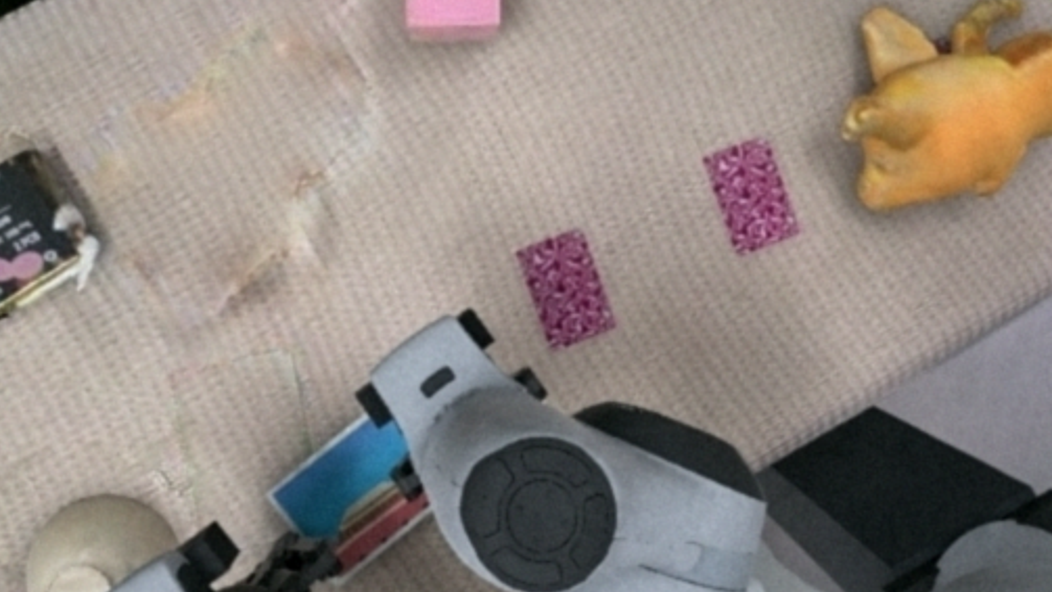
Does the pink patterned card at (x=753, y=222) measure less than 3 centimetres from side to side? no
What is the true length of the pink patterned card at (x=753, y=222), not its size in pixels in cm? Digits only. 8.7
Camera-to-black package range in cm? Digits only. 74.2
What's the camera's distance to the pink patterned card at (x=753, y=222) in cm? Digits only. 83.1
